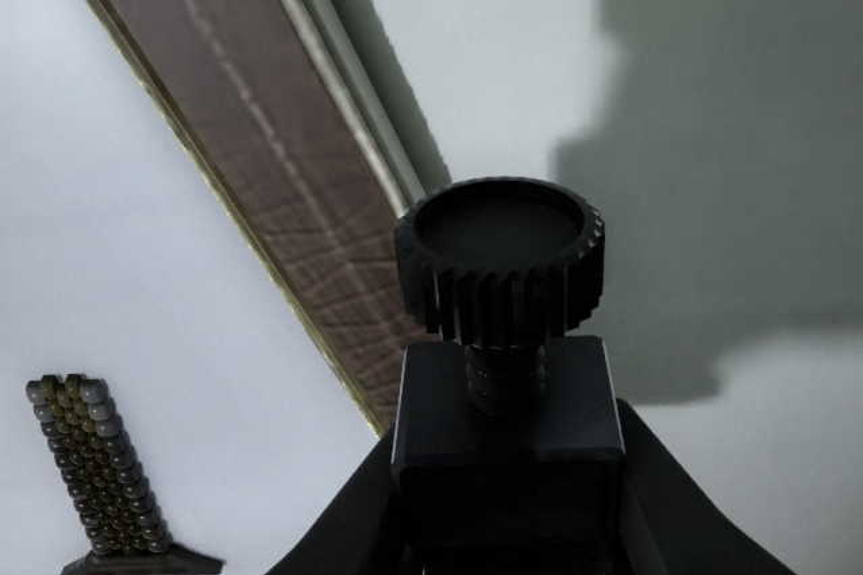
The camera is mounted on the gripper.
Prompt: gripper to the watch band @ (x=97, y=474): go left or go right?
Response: left

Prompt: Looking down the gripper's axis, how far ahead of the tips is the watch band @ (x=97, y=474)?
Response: about 31 millimetres

